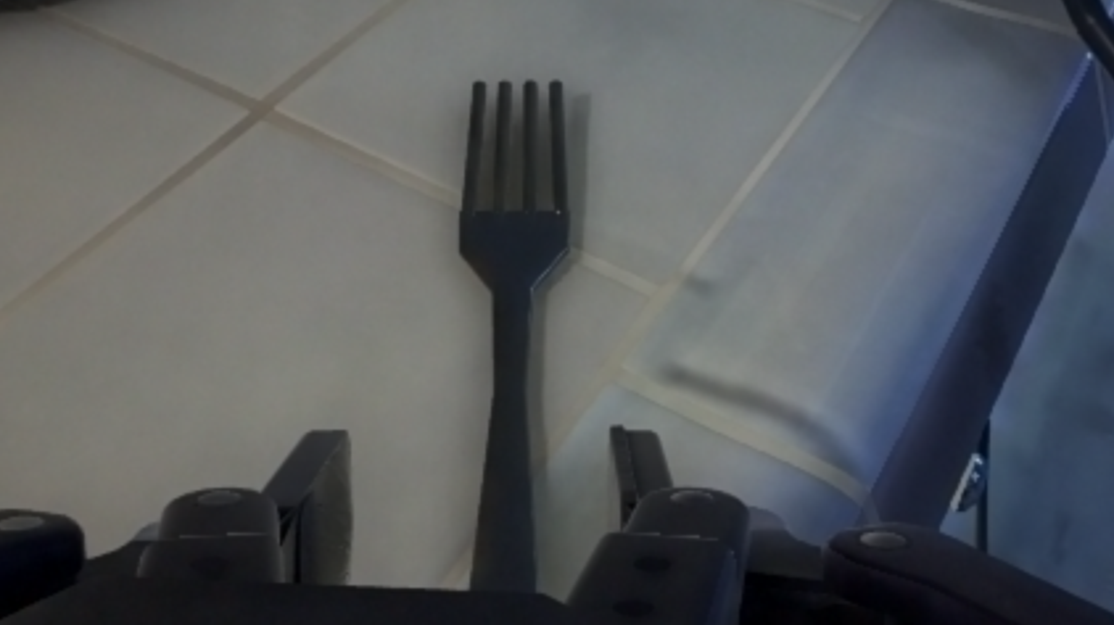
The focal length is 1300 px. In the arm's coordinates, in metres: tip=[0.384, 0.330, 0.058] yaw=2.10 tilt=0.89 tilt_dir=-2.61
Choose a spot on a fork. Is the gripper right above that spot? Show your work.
Fork: pixel (510, 254)
Going straight down, the gripper lands at: (493, 597)
Offset right in the picture ≈ 0.000 m
Offset up in the picture ≈ 0.074 m
Picture right, in the arm's axes = (cos(yaw), sin(yaw)) = (cos(2.10), sin(2.10)) = (-0.505, 0.863)
Picture up, in the arm's axes = (-sin(yaw), cos(yaw)) = (-0.863, -0.505)
Move = offset right × picture right + offset up × picture up = 0.000 × (-0.505, 0.863) + 0.074 × (-0.863, -0.505) = (-0.064, -0.037) m
New position = tip + move = (0.384, 0.330) + (-0.064, -0.037) = (0.320, 0.293) m
Distance to move = √((-0.064)² + (-0.037)²) = 0.074 m
Lined up (within 0.02 m)? 0.074 ≥ 0.02, so no
